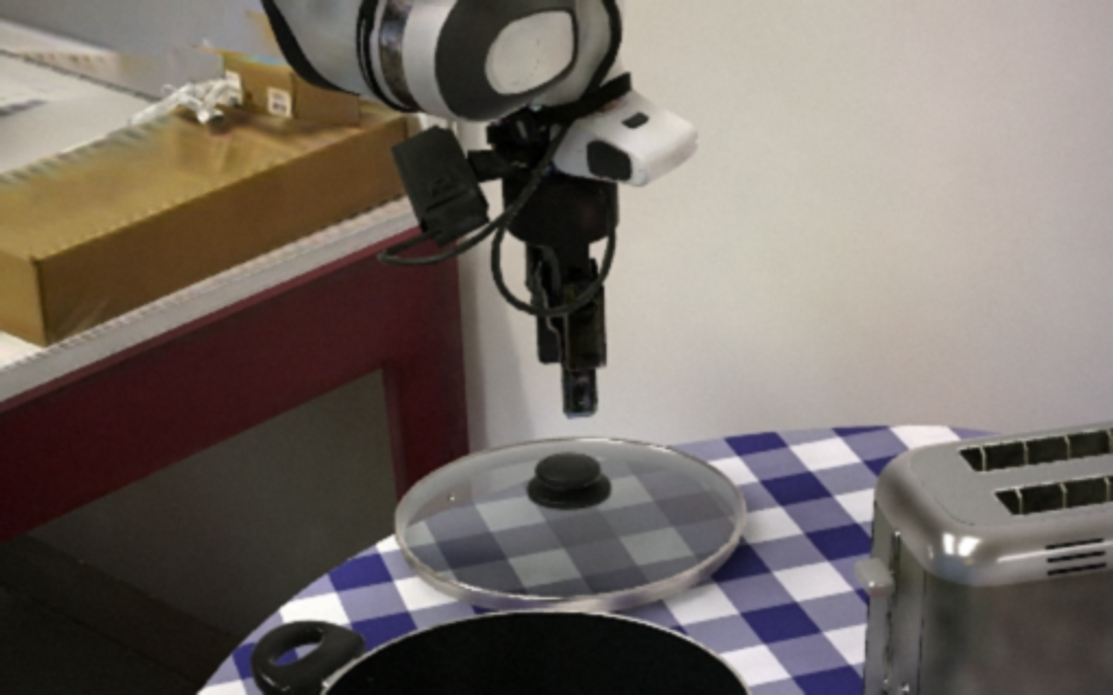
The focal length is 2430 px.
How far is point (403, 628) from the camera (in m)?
1.596
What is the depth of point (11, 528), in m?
2.082
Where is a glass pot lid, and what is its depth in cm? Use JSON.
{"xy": [511, 537], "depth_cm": 164.5}
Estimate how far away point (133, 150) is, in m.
2.309
